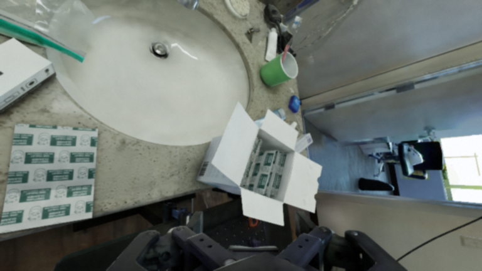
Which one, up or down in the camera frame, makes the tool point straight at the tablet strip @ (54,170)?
Up

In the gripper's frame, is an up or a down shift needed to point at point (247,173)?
Up

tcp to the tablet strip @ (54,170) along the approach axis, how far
7.1 cm

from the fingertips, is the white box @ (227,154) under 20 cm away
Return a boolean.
True

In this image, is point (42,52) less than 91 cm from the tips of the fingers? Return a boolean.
True

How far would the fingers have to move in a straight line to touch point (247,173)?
12.7 cm

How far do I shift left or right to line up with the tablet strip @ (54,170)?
Left 26.8 cm

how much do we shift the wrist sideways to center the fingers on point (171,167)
Left 14.3 cm

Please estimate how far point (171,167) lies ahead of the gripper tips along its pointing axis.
17.6 cm

